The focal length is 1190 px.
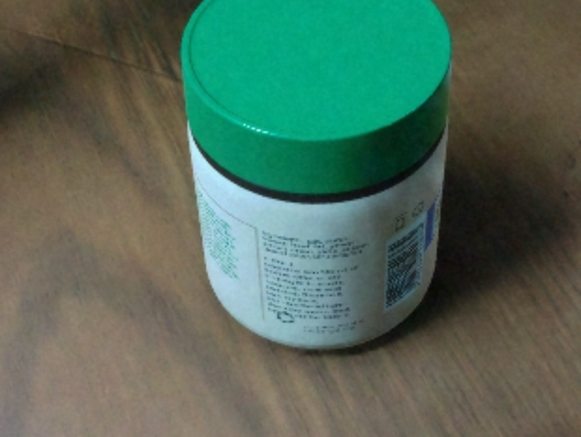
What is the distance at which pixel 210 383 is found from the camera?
1.062 ft

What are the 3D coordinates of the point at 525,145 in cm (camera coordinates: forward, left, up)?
(37.7, -7.5, 2.3)

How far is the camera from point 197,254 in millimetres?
353

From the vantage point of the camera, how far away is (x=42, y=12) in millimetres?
426

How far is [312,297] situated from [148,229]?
2.94 inches

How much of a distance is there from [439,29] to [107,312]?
0.415ft

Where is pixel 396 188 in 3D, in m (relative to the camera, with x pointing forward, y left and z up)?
(0.281, -0.025, 0.007)

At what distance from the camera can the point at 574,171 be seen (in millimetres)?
369

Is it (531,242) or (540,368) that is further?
(531,242)

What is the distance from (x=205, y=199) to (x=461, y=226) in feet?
0.30

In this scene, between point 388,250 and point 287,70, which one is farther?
point 388,250

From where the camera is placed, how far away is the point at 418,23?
286 millimetres

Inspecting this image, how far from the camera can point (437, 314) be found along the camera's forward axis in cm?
33.6

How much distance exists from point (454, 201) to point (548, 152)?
37mm

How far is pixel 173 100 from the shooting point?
39.5 cm

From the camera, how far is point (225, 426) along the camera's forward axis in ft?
1.03

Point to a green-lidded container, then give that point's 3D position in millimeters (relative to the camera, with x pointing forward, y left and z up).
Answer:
[364,265], at (297, -18, -12)
